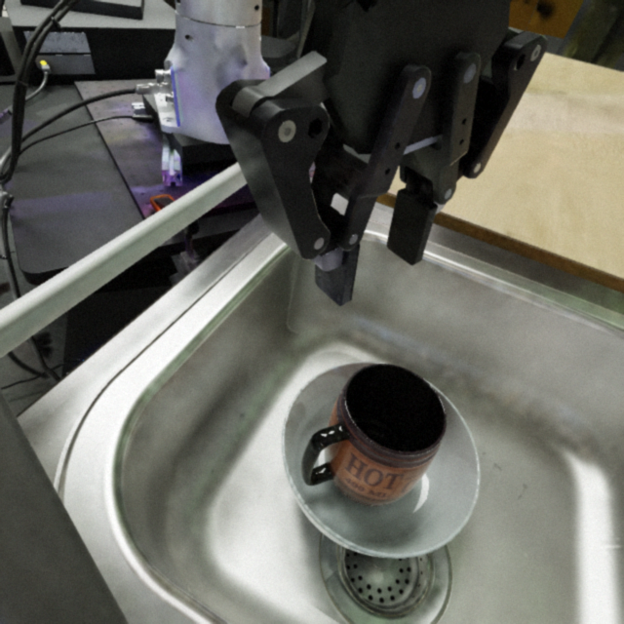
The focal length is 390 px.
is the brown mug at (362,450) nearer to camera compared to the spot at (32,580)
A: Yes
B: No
B: No
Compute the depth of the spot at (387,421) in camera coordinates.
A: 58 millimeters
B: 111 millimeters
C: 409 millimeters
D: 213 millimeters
C: 409 millimeters
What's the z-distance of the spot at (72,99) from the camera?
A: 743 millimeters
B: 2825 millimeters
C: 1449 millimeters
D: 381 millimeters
A: 743 millimeters
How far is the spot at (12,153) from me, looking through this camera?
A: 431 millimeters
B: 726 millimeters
A: 431 millimeters
